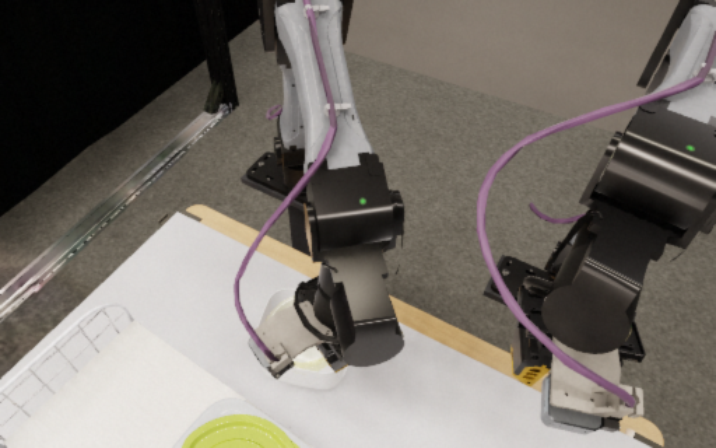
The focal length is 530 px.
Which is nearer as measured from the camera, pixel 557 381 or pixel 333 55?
pixel 557 381

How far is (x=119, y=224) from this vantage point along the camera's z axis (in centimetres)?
167.9

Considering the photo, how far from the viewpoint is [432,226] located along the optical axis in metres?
1.72

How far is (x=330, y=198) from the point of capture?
454mm

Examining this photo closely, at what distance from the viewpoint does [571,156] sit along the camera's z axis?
1.95 metres

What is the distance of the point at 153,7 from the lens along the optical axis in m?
1.57

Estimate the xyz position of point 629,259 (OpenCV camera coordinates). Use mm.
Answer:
(180, 24, 351)

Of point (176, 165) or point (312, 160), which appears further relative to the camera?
point (176, 165)

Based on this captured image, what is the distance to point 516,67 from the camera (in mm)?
2303

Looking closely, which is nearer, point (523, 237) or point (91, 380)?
point (91, 380)

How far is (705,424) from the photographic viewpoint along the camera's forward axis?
133.1 cm

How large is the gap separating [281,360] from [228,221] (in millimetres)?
435

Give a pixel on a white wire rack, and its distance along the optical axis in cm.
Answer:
(161, 385), 49.2 cm

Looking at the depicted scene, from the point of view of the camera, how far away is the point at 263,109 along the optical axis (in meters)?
2.06

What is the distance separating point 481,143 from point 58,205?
147.3 centimetres

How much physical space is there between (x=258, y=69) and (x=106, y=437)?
196.4 centimetres

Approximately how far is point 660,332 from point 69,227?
178.8 centimetres

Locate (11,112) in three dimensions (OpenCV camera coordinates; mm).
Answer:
(-854, -274, 1311)
